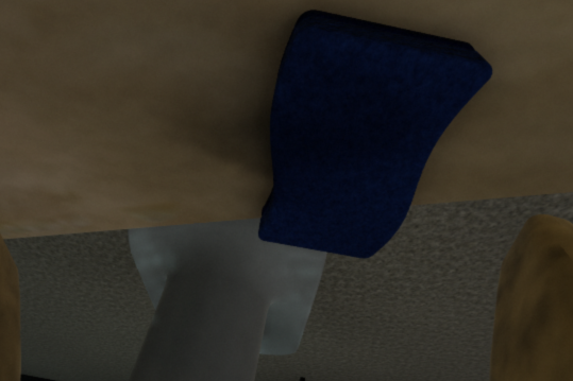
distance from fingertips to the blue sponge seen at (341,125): 2.4 inches
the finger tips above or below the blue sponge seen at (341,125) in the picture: below
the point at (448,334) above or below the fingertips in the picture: below
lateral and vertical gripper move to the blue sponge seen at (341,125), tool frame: 1.2 inches right, 0.4 inches up
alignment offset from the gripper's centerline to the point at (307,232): 0.9 inches right, 2.1 inches down
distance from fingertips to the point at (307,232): 3.5 inches
